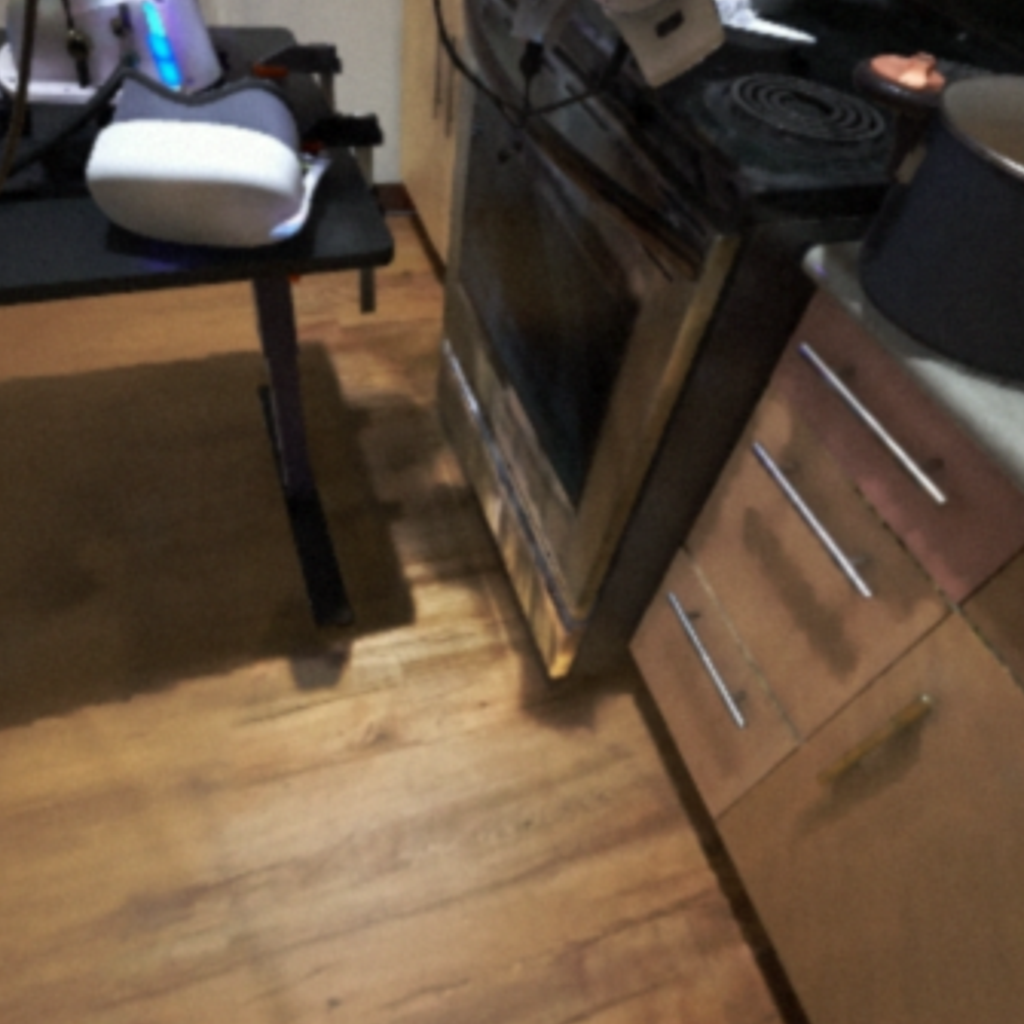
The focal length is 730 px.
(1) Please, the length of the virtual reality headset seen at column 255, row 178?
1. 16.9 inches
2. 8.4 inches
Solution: 2
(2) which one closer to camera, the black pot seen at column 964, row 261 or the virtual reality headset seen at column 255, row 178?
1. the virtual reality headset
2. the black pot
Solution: 2
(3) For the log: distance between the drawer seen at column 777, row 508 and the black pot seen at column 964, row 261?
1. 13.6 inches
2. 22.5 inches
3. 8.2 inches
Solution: 1
